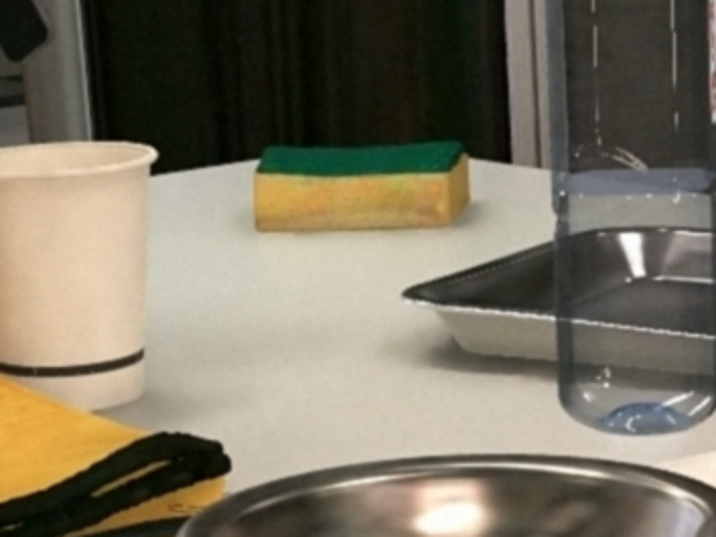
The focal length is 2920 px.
Does the white paper cup near (69, 270) or the point at (270, 78) sit farther from the camera?
[A] the white paper cup near (69, 270)
[B] the point at (270, 78)
Answer: B
Answer this for the image: the point at (461, 465) closer to the camera than the plastic bottle near (623, 90)?
[A] Yes
[B] No
Answer: A
Is the point at (236, 114) in excess of 300 cm from the lens?
[A] Yes
[B] No
Answer: B
I want to know how far the point at (114, 250) is from the camera.
[A] 211.2 cm
[B] 103.1 cm
Answer: B
How long would a straight line from the white paper cup near (69, 270) to the plastic bottle near (623, 90) be?
[A] 10.0 cm
[B] 21.4 cm
[C] 97.3 cm
[D] 45.6 cm
Answer: B
Is the point at (368, 367) nearer to the camera than the point at (185, 11), or the other way round?
[A] the point at (368, 367)
[B] the point at (185, 11)
Answer: A
